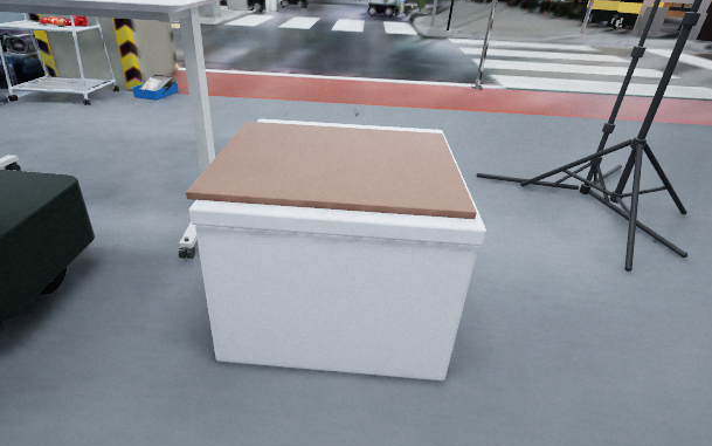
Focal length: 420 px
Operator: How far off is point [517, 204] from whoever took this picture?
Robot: 1.90 meters
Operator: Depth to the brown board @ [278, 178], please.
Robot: 0.91 meters
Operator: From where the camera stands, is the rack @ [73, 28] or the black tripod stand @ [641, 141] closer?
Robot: The black tripod stand
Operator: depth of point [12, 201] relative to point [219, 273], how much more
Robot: 0.13 meters
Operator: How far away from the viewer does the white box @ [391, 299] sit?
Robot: 0.92 meters
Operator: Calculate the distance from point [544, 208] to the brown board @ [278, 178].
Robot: 1.39 meters
